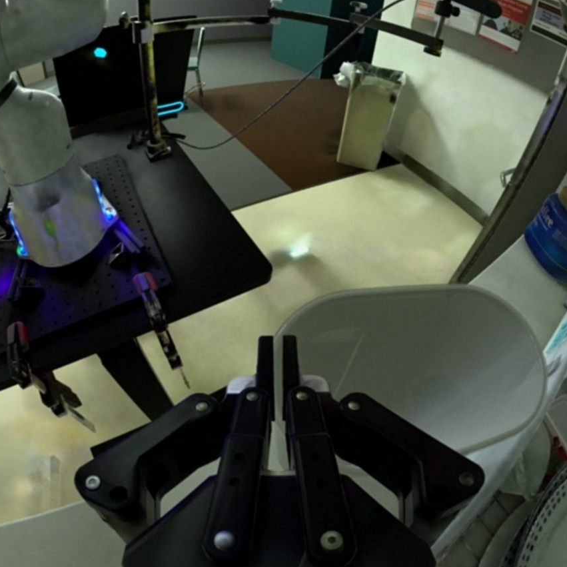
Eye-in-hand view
Query: remaining end effector advance to the robot desk at pixel (41, 322)? (in cm) Roughly is fine. Just the number.
Result: 19
Query: The robot desk at pixel (41, 322) is on the left or the right of the end effector?
Result: left
